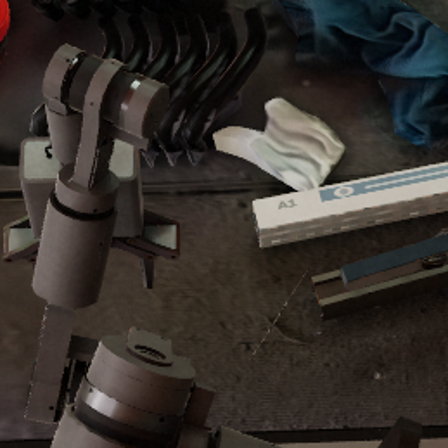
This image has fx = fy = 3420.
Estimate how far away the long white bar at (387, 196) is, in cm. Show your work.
Real span ≈ 4.5 cm
Edges: (383, 174), (393, 221)
Span in the image = √((393 - 383)² + (221 - 174)²) = 48 px
Distance = focal length × real span / span in the image = 3420 × 4.5 / 48 = 320.6 cm
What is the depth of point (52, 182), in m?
2.82
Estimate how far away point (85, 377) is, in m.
2.47
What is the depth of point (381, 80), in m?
3.25
